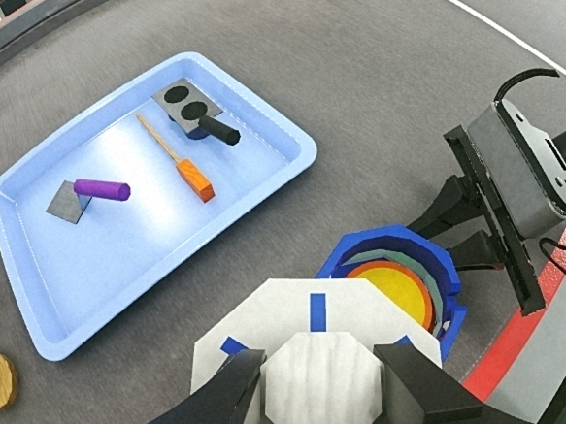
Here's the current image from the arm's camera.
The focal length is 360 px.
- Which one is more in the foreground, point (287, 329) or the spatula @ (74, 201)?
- point (287, 329)
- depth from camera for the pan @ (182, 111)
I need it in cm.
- 38.5 centimeters
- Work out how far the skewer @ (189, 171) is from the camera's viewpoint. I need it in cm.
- 34.8 centimeters
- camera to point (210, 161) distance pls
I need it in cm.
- 38.2 centimeters
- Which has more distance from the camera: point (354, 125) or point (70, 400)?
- point (354, 125)
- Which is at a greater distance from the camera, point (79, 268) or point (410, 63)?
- point (410, 63)
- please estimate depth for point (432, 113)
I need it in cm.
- 41.7 centimeters
